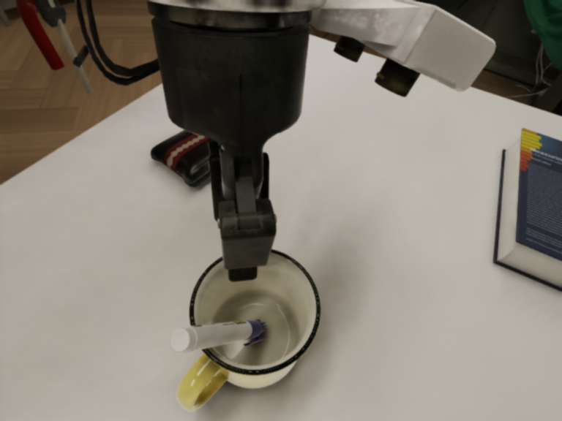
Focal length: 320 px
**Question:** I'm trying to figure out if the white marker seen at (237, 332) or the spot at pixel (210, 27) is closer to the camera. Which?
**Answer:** The spot at pixel (210, 27).

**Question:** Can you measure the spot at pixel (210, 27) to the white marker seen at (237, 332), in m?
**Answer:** 0.196 meters.

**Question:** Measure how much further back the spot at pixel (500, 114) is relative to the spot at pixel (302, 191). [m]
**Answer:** 0.154 meters.

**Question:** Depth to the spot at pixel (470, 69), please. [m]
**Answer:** 0.130 meters.

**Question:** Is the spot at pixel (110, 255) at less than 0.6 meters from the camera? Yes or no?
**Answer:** Yes.

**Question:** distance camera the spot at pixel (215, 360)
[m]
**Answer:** 0.208 meters.

